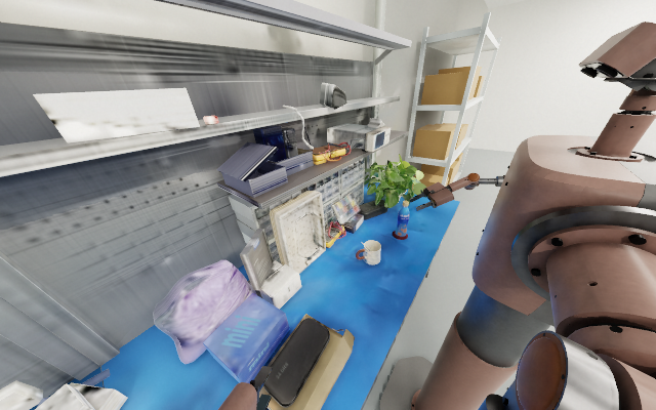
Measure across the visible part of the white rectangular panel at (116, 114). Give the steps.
True size ≈ 9.0 cm
Opposite edges: (115, 91), (117, 137)
Size in pixels = √((117 − 115)² + (137 − 91)²) = 46 px
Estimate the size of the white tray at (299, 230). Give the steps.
True size ≈ 36.5 cm
Opposite edges: (294, 196), (302, 271)
Size in pixels = √((302 − 294)² + (271 − 196)²) = 75 px
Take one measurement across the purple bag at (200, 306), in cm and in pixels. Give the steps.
True size ≈ 19.9 cm
Opposite edges: (175, 284), (220, 324)
Size in pixels = √((220 − 175)² + (324 − 284)²) = 60 px
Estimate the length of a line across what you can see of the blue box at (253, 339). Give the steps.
True size ≈ 18.9 cm
Opposite edges: (229, 315), (270, 356)
Size in pixels = √((270 − 229)² + (356 − 315)²) = 58 px
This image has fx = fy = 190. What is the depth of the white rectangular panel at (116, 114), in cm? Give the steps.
Depth = focal length × true size ÷ size in pixels = 190 × 9.0 ÷ 46 = 37.2 cm
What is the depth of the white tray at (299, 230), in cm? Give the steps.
Depth = focal length × true size ÷ size in pixels = 190 × 36.5 ÷ 75 = 92.5 cm
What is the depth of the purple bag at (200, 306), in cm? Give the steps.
Depth = focal length × true size ÷ size in pixels = 190 × 19.9 ÷ 60 = 63.0 cm
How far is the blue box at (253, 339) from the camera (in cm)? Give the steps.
Depth = focal length × true size ÷ size in pixels = 190 × 18.9 ÷ 58 = 61.9 cm
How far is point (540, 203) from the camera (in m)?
0.287
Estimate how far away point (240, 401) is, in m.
0.309
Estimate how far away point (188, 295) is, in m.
0.581
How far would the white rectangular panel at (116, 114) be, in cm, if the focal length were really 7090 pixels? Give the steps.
Depth = focal length × true size ÷ size in pixels = 7090 × 9.0 ÷ 46 = 1387.2 cm
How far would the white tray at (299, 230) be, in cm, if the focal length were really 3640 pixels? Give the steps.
Depth = focal length × true size ÷ size in pixels = 3640 × 36.5 ÷ 75 = 1771.5 cm
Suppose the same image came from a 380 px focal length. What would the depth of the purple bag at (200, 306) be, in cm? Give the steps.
Depth = focal length × true size ÷ size in pixels = 380 × 19.9 ÷ 60 = 126.0 cm
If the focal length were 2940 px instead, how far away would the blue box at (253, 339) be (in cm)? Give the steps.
Depth = focal length × true size ÷ size in pixels = 2940 × 18.9 ÷ 58 = 958.0 cm
